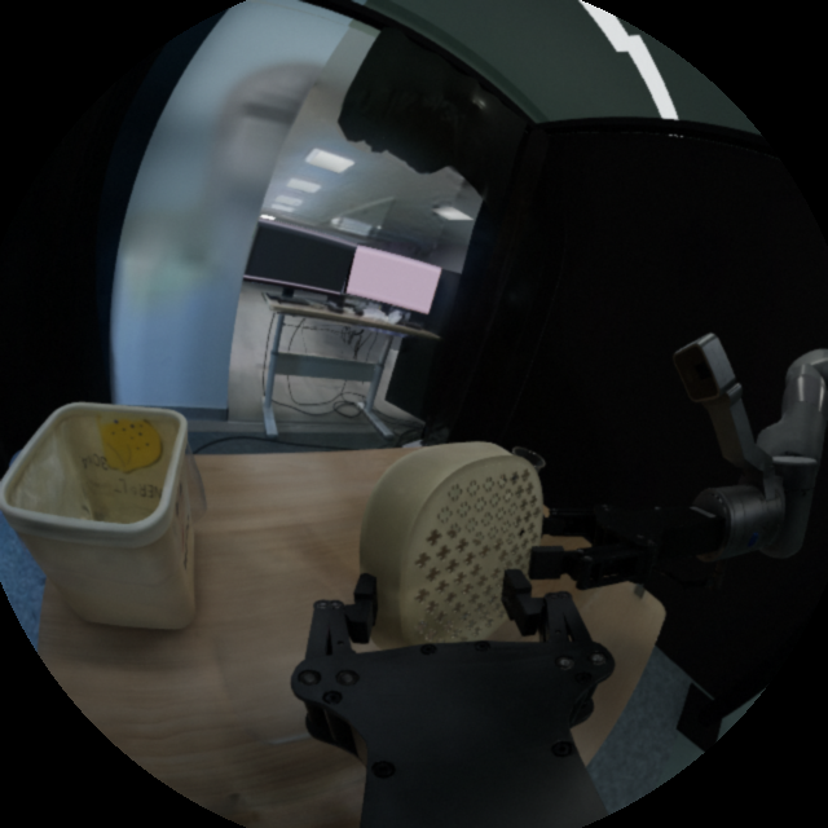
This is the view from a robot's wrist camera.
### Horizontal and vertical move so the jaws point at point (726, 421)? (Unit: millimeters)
right: 218 / up: 76

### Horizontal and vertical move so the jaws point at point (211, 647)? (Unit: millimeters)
left: 191 / down: 123

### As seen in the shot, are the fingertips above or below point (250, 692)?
above

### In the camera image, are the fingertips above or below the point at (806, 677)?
above

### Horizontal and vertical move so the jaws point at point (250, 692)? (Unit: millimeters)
left: 147 / down: 147

